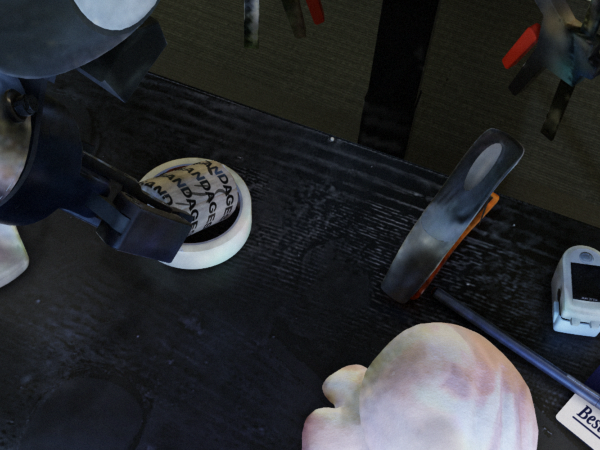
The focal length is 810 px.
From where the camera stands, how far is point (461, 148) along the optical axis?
66.44 inches

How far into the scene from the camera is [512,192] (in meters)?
1.62

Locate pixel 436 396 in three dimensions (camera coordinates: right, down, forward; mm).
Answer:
(72, 91, 430)

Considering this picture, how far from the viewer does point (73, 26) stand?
0.821 ft

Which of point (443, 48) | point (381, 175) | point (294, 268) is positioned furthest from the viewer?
point (443, 48)

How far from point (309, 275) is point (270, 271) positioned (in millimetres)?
30

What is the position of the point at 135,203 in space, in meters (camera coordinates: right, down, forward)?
(-0.088, -0.011, 0.432)

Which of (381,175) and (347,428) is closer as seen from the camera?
(347,428)

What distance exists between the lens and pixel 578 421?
1.855 feet

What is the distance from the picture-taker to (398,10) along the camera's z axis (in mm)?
1094

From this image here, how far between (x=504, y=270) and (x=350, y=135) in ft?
3.54

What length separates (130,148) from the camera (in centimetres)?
69.4

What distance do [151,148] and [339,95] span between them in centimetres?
110.8

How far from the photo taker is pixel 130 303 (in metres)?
0.60

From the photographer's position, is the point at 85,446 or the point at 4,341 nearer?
the point at 85,446

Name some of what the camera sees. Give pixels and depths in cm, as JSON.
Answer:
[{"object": "pulse oximeter", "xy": [577, 303], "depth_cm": 58.4}, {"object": "pen", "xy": [483, 323], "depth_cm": 60.0}]

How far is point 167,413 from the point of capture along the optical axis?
557 millimetres

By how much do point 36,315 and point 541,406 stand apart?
37.0 centimetres
